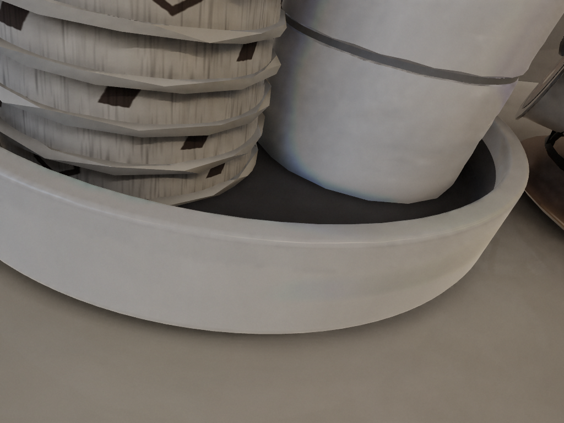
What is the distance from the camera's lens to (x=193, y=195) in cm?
11.6

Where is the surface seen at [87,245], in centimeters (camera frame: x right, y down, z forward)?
(-4.0, 0.7, 7.8)

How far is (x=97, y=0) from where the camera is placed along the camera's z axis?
7.7 cm

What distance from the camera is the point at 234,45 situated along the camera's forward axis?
9.7 cm

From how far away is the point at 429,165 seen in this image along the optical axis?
0.430ft

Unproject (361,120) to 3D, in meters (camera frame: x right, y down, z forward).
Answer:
(0.025, -0.029, 0.121)

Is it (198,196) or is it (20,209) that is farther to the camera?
(198,196)

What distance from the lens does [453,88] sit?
113 millimetres

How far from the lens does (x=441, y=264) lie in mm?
98

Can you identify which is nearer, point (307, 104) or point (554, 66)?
point (307, 104)

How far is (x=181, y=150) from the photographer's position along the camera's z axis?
105mm

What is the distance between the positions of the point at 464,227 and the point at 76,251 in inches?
3.47

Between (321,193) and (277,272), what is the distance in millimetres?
60

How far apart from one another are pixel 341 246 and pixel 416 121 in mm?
61

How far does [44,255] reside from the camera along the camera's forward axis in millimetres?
85

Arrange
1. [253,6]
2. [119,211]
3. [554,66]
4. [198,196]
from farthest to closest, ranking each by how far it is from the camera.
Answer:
[554,66]
[198,196]
[253,6]
[119,211]
